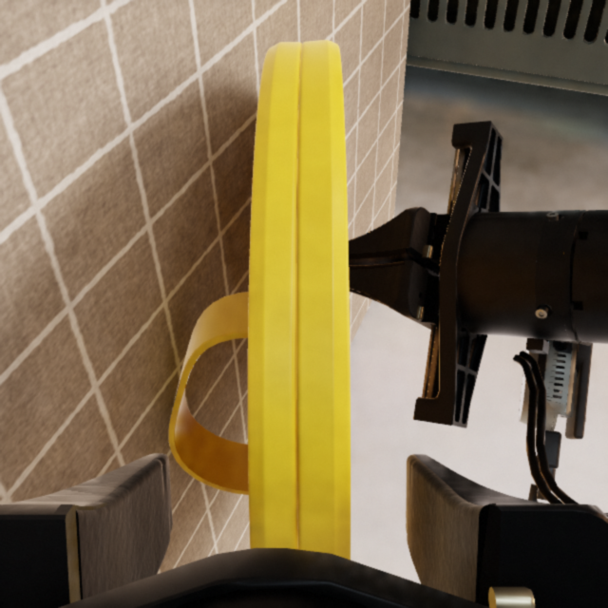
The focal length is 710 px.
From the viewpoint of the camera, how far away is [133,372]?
283 millimetres

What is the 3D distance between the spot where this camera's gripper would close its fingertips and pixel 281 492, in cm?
1.2

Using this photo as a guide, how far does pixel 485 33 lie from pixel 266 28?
1.017 feet

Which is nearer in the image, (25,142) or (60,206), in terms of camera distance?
(25,142)

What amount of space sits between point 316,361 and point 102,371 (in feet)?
0.397

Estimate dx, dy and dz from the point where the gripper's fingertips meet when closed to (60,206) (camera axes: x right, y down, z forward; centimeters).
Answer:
(-7.1, -7.9, 3.4)

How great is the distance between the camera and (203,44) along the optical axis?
0.270 meters

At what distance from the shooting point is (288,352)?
0.558 ft

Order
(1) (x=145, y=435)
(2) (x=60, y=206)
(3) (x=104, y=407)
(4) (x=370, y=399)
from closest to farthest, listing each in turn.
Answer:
(2) (x=60, y=206), (3) (x=104, y=407), (1) (x=145, y=435), (4) (x=370, y=399)

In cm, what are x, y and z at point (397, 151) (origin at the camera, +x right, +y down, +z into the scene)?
(8.2, -13.4, 62.1)

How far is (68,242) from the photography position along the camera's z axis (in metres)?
0.224

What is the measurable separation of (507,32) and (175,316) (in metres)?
0.400

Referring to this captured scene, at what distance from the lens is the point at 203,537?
40.7 cm

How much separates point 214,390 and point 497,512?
0.879 ft

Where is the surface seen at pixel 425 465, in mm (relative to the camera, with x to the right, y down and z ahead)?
(28, 37, 164)

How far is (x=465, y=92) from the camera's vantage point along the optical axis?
0.977 meters

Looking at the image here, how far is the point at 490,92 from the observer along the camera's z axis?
3.198 feet

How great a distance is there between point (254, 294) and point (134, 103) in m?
0.102

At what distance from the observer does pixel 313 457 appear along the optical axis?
169 millimetres

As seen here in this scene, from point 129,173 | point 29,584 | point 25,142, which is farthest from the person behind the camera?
point 129,173

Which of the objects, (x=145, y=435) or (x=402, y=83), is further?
(x=402, y=83)

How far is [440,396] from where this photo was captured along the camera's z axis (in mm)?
316

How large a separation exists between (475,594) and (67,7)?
181 millimetres

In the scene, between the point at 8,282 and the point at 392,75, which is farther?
the point at 392,75

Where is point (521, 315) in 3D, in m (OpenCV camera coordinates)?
(0.092, 0.005, 0.299)

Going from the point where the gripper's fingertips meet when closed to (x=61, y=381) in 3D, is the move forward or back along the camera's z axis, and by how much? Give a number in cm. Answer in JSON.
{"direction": "forward", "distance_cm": 5.8}

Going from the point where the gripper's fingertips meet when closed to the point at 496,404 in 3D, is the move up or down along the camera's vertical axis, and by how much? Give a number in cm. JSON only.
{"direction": "down", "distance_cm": 3.4}
